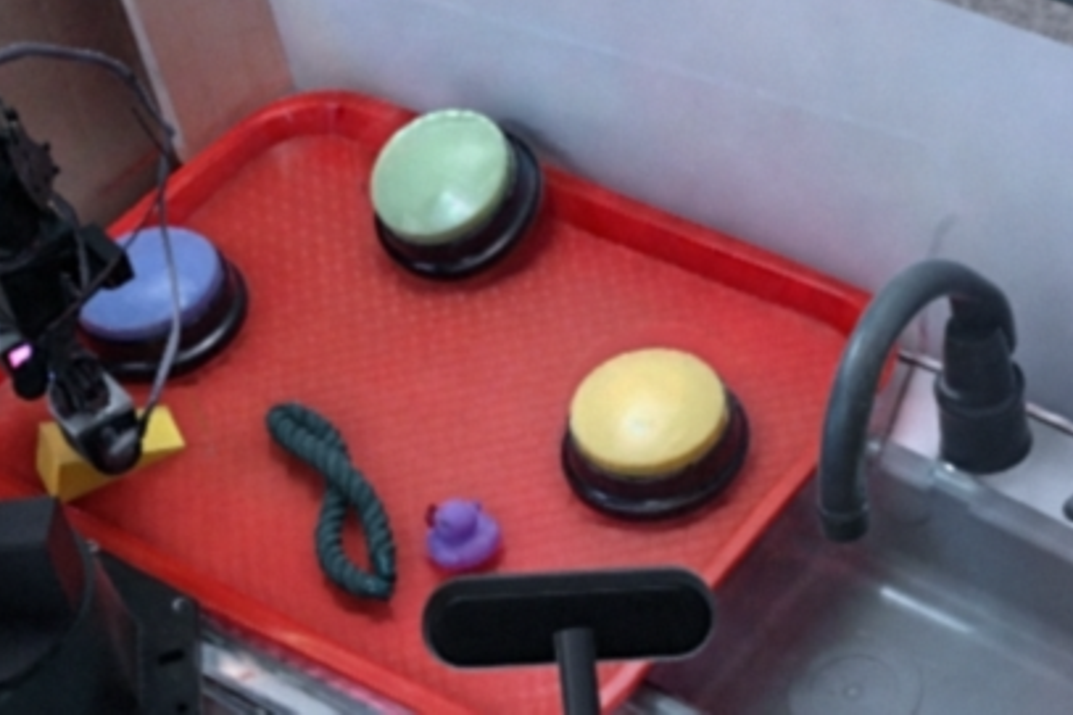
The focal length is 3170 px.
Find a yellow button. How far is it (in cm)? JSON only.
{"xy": [647, 449], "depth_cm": 142.9}
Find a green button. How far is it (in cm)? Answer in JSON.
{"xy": [462, 175], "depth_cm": 156.0}
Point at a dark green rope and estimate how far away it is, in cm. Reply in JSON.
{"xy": [346, 481], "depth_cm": 145.0}
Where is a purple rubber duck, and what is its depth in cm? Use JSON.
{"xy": [457, 526], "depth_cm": 141.1}
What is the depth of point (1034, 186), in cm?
140.0
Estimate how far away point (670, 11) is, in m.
1.47
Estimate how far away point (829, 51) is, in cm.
142.4
